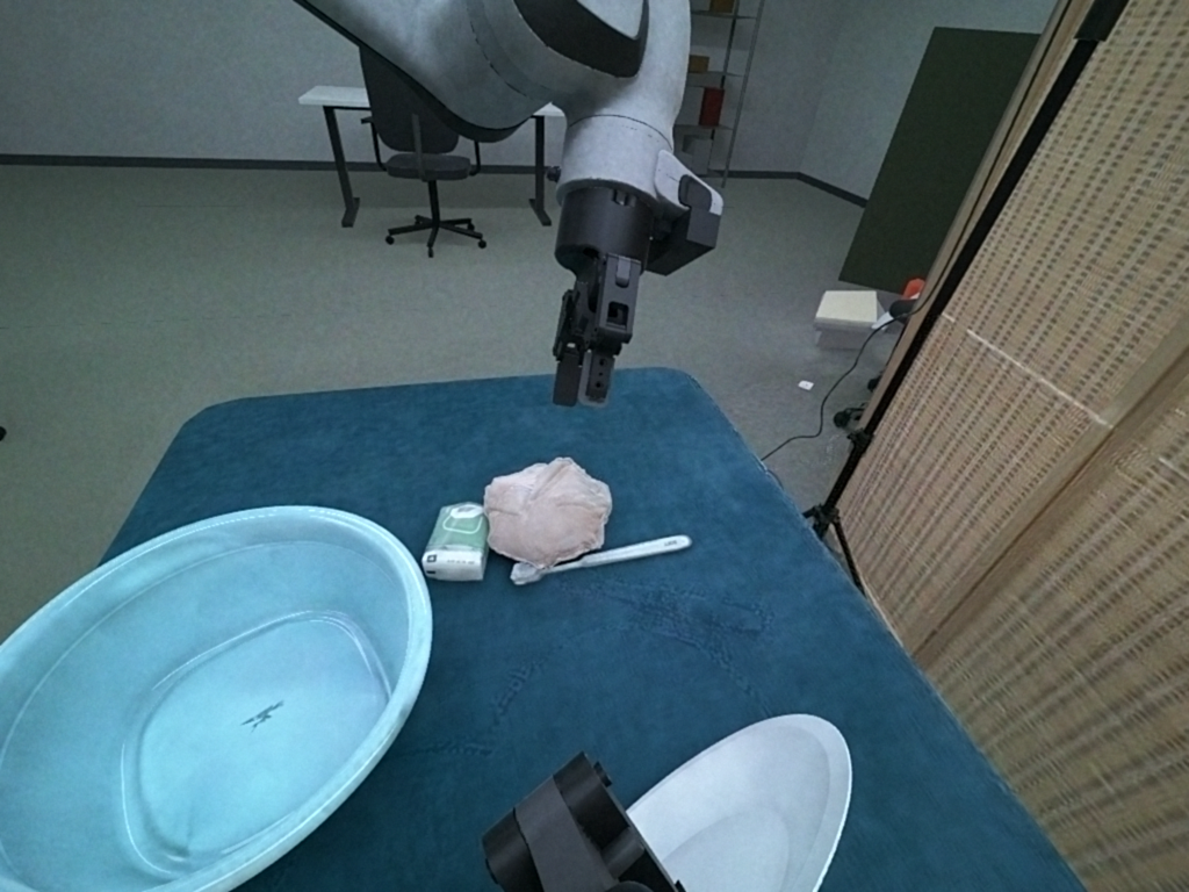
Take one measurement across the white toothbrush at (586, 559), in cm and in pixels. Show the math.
Actual span ≈ 19.0 cm
Edges: (510, 575), (690, 539)
Span in pixels = √((690 − 510)² + (575 − 539)²) = 184 px
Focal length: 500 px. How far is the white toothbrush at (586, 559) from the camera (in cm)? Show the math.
Depth = focal length × actual span ÷ span in pixels = 500 × 19.0 ÷ 184 = 51.6 cm
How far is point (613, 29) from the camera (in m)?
0.322
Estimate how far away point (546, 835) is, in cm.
9.3
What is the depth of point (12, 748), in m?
0.295
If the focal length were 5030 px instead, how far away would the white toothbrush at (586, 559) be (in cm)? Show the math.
Depth = focal length × actual span ÷ span in pixels = 5030 × 19.0 ÷ 184 = 519.4 cm
